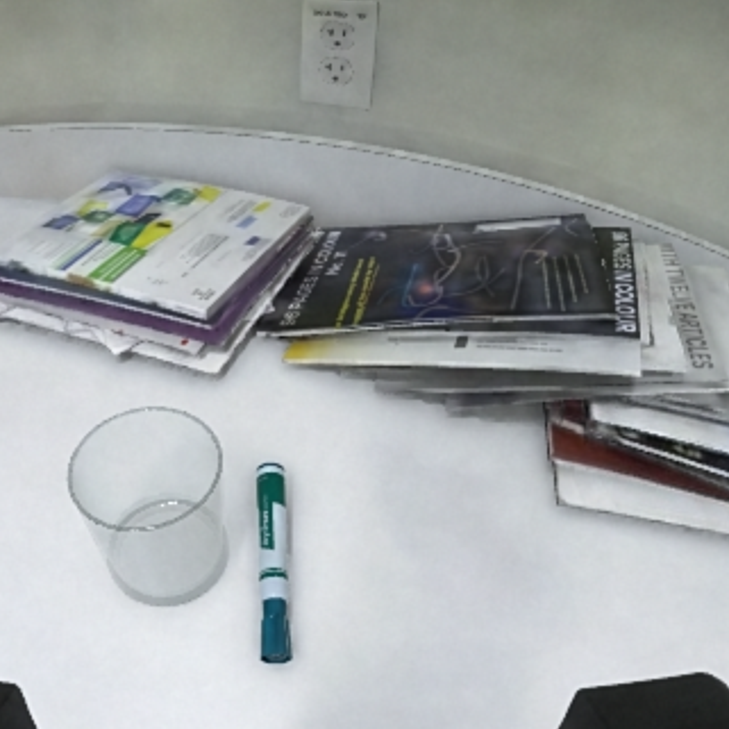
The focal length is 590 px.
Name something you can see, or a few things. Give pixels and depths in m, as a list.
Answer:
- dark magazine [557, 260]: 0.493 m
- clear glass cup [178, 546]: 0.270 m

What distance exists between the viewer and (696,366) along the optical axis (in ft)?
1.335

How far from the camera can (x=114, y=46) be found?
581 millimetres

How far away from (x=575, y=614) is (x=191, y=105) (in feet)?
2.060

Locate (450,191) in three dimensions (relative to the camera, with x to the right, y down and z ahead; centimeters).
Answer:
(9.2, -18.2, 60.1)

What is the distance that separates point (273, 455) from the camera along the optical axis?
1.333 ft

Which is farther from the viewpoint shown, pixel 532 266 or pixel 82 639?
pixel 532 266

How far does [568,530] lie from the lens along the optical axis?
388 millimetres

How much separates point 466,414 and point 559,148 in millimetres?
312

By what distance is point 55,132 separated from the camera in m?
0.633

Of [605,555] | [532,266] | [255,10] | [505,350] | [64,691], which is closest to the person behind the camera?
[64,691]

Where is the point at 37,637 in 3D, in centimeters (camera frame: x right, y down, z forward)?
(-19.1, 15.4, 28.0)

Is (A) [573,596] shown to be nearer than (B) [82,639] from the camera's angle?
No

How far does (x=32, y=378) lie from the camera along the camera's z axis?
0.441 metres

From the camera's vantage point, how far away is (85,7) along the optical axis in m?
0.550

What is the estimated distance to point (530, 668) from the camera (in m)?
0.308

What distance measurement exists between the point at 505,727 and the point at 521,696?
0.022m

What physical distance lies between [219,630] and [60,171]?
0.629 m
